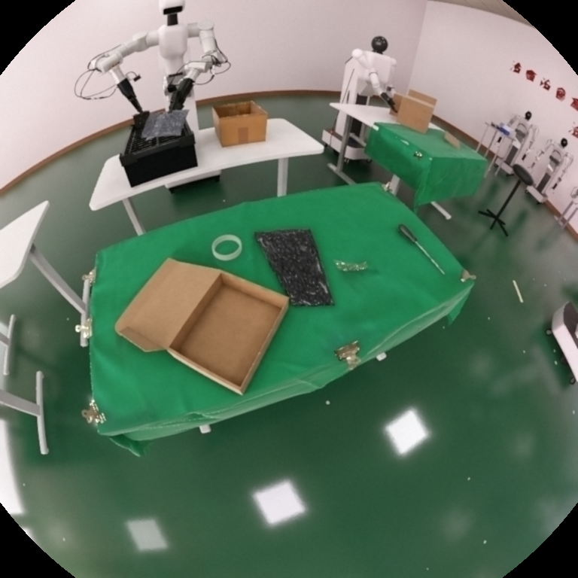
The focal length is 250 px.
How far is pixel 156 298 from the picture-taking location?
587 millimetres

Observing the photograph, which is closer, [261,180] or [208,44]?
[208,44]

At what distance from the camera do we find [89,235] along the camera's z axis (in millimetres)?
1723

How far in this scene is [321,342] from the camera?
562 millimetres

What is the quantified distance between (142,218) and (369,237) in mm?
1927

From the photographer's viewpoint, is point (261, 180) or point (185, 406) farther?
point (261, 180)

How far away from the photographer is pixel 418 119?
146.9 centimetres

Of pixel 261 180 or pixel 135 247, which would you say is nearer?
pixel 135 247

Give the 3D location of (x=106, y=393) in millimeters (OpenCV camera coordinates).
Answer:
(-436, 251, 441)

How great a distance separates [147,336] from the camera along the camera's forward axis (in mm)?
508

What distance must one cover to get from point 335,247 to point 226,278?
34.2 centimetres

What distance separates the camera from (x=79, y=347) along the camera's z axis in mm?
1167

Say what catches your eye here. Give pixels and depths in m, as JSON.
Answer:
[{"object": "open shallow carton", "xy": [229, 350], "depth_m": 0.535}, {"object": "wrapped pack", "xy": [298, 254], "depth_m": 0.699}, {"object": "plastic package", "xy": [176, 119], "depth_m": 0.835}, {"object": "brown cardboard box", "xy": [248, 126], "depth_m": 1.024}]

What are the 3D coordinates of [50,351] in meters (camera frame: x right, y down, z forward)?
(-1.661, 0.437, 1.107)

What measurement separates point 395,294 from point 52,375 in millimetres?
1975

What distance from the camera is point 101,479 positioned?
0.763 meters

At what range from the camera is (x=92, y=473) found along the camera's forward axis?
0.767 metres

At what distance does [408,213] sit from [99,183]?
57.05 inches
